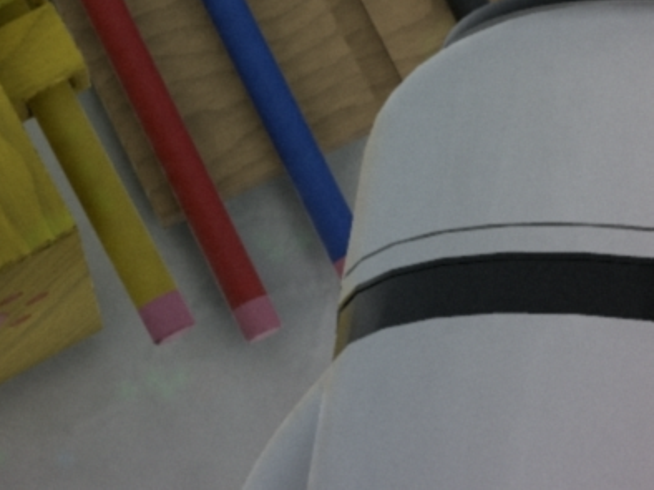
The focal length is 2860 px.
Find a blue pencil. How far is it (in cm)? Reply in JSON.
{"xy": [258, 77], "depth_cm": 59.3}
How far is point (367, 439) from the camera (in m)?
0.23
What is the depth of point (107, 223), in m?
0.51
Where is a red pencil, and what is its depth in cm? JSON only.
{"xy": [156, 105], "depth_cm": 59.2}
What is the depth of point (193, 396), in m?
0.59
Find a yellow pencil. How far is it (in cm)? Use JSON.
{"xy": [155, 284], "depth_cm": 50.5}
